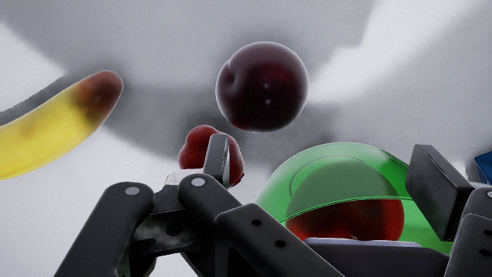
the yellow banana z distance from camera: 23.4 centimeters
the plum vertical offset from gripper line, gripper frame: 1.4 centimeters up
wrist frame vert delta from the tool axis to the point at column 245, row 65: 2.5 centimeters up
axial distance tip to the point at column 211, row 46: 8.4 centimeters
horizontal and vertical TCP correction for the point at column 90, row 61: 12.7 centimeters left; 1.8 centimeters up
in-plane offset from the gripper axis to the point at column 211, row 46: 5.2 centimeters left; 2.8 centimeters up
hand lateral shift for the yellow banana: 14.6 centimeters left
